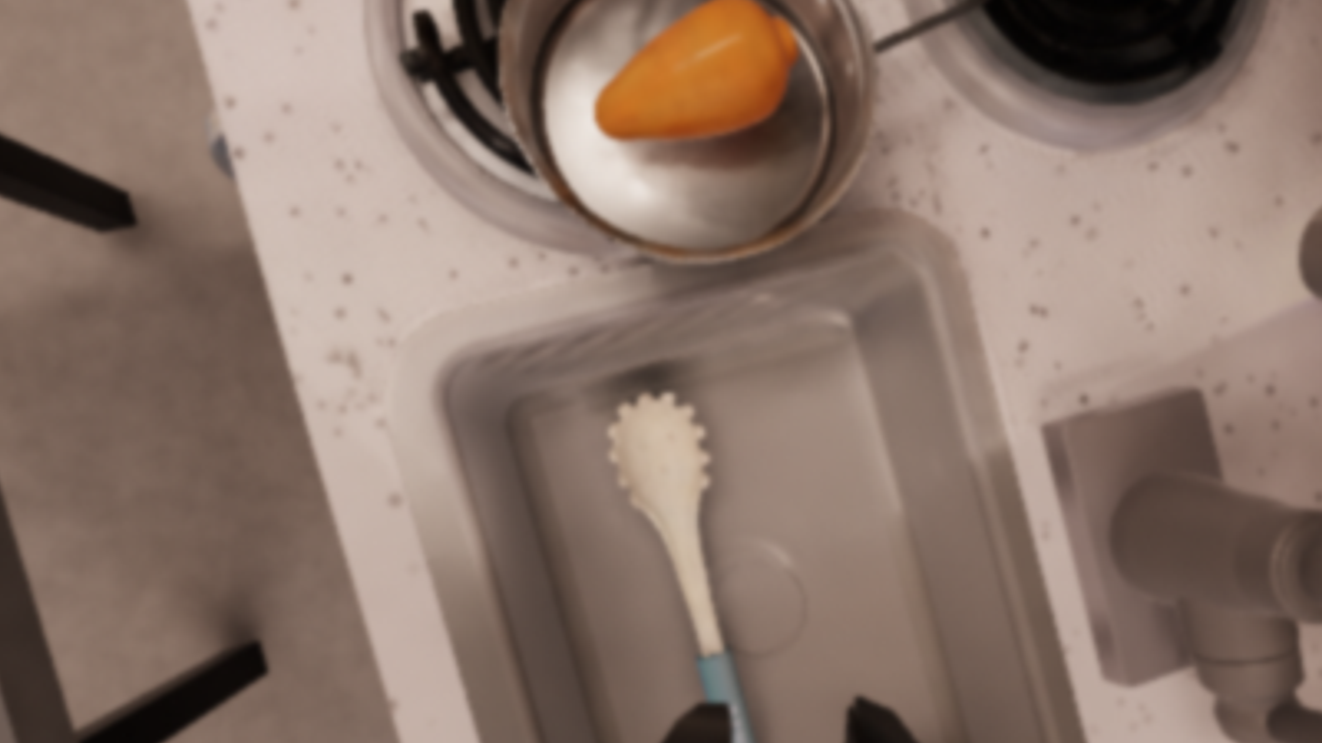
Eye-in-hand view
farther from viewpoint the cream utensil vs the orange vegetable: The cream utensil.
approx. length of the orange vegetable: 54 millimeters.
